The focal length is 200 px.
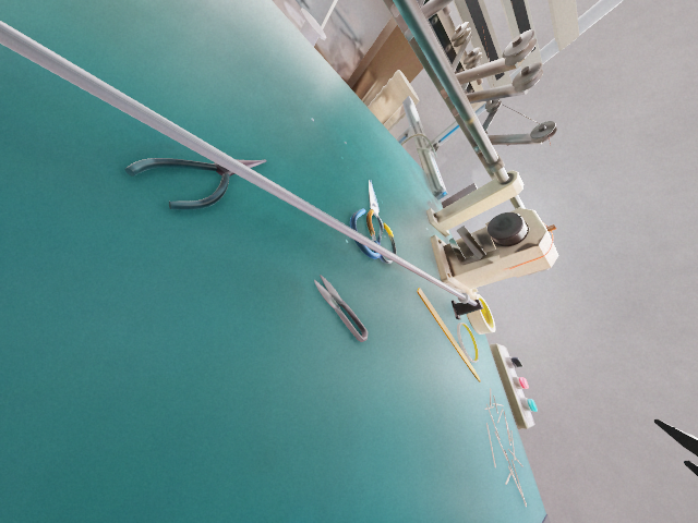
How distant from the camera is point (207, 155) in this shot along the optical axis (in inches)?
5.99

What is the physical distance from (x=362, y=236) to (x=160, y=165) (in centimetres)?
19.2

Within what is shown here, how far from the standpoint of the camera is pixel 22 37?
10.4cm

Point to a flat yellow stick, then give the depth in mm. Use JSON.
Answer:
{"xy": [432, 309], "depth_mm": 389}

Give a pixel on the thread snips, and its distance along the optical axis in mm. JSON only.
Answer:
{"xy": [329, 299], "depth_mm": 232}

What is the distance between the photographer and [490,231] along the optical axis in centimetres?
43.1

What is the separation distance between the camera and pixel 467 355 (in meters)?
0.411

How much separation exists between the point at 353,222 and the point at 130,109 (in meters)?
0.240

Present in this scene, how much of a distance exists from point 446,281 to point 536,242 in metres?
0.178

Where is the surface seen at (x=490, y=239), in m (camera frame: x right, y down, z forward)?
(0.324, -0.051, 0.465)

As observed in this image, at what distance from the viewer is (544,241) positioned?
1.301 ft

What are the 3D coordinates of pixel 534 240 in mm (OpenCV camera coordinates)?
(363, -41, 395)

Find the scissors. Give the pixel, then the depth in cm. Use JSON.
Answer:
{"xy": [372, 202], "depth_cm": 39.6}

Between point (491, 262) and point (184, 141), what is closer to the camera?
point (184, 141)

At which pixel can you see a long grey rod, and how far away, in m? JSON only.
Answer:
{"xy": [86, 82], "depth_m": 0.116}

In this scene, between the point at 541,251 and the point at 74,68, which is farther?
the point at 541,251

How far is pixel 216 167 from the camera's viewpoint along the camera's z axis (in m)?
0.197

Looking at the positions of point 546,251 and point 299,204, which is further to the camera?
point 546,251

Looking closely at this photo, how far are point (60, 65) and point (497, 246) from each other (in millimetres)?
589

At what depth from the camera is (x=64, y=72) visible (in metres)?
0.112

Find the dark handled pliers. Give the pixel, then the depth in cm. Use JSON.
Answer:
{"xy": [217, 194], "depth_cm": 18.5}

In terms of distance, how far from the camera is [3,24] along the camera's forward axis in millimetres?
101

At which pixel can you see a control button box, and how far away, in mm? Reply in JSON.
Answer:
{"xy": [507, 378], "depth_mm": 490}
